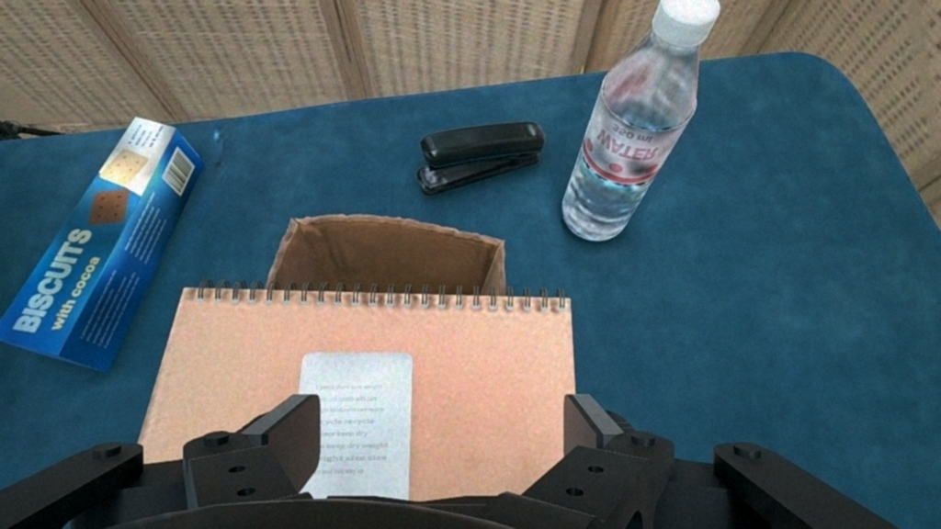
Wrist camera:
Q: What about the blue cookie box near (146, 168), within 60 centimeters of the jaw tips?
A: yes
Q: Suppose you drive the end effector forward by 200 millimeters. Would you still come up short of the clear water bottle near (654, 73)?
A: no
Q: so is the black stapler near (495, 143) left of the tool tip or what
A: no
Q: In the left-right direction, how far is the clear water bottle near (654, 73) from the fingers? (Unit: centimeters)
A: right by 11.6
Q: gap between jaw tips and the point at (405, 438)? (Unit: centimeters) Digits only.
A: 10.4
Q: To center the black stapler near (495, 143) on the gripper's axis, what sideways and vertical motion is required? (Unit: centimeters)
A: right by 3.1 and up by 15.4
